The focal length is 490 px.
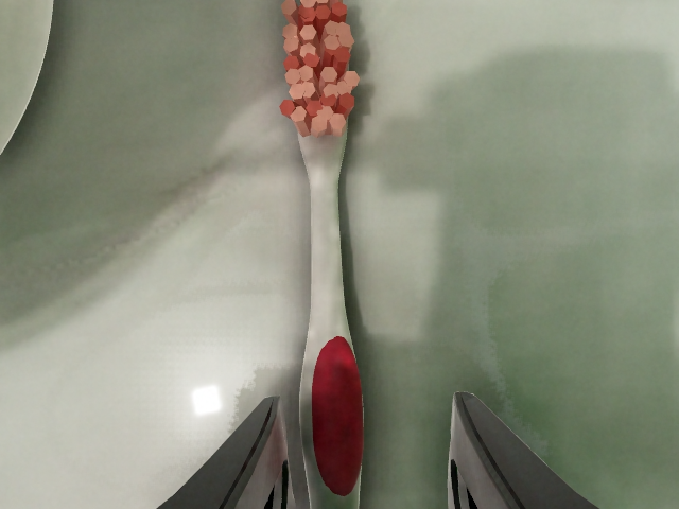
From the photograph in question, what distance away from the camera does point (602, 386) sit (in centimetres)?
11.1

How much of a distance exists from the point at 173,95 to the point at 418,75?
5.9cm

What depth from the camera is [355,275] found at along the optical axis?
0.113 m

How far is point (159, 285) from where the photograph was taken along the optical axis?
0.114 meters

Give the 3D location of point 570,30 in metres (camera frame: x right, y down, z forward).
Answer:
(0.055, -0.054, 0.116)

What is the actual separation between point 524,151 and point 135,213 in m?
0.093

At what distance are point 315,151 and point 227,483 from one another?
0.070 m

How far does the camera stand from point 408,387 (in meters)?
0.112

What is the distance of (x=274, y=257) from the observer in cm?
11.4

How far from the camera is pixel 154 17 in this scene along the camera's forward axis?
118mm

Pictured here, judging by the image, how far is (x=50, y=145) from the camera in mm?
117

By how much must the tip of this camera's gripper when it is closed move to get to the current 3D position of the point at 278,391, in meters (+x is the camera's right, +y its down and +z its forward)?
(-0.019, -0.002, 0.015)

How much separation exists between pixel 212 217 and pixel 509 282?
71 millimetres

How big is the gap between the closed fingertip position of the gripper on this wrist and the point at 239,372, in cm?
3.3

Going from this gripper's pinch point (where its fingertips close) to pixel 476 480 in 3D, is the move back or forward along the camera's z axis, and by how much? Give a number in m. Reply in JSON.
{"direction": "back", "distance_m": 0.024}

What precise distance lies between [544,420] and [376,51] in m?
0.095

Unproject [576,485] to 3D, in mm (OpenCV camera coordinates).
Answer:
(53, 52, 109)

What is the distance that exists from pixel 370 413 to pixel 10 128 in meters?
0.102

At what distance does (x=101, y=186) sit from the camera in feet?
0.380

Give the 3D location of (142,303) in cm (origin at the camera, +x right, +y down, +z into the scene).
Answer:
(-4.6, 1.2, 11.4)

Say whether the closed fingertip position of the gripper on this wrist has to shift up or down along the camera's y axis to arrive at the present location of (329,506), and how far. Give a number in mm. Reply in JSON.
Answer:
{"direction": "down", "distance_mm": 17}

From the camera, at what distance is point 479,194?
4.49 inches
